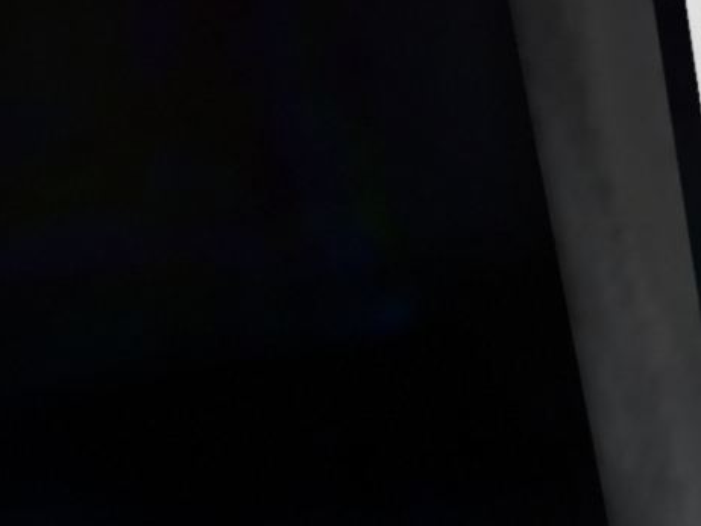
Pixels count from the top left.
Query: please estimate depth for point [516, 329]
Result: 14.0 cm
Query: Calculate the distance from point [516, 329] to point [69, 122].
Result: 4.6 cm
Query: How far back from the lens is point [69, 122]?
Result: 12.6 cm
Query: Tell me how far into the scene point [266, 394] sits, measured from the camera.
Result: 13.8 cm
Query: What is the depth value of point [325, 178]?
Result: 13.2 cm
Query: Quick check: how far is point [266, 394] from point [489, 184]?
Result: 2.8 cm
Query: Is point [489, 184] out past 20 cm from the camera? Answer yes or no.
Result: no
